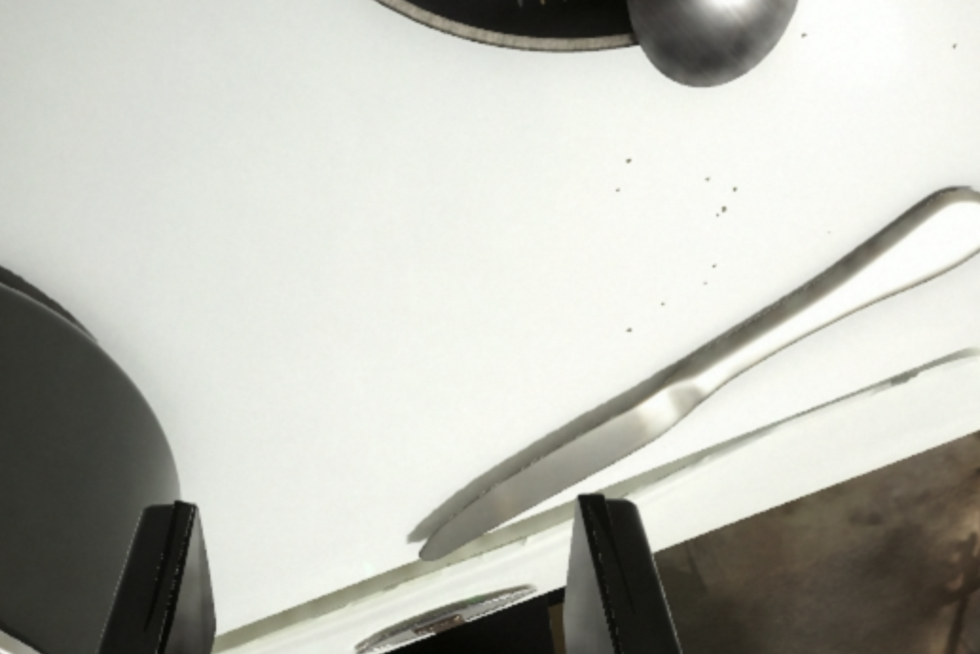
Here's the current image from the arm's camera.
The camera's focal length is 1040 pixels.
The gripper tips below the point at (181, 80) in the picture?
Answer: yes
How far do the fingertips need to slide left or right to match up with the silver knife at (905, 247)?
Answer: 6.6 inches to the right
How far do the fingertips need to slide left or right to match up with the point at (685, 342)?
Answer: 4.0 inches to the right
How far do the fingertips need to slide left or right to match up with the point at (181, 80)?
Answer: 2.2 inches to the left
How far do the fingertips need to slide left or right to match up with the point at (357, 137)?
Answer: 0.3 inches to the left
